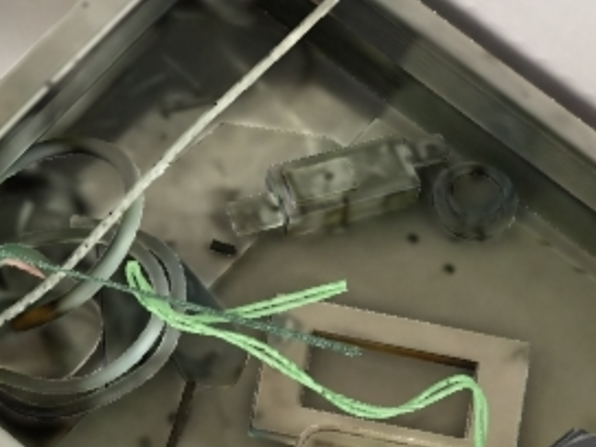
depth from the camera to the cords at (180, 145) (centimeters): 197
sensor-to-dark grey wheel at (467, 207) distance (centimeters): 214
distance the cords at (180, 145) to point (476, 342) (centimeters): 20
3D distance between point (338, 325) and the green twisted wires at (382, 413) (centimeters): 21
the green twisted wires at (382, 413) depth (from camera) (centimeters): 189
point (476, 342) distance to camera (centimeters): 211
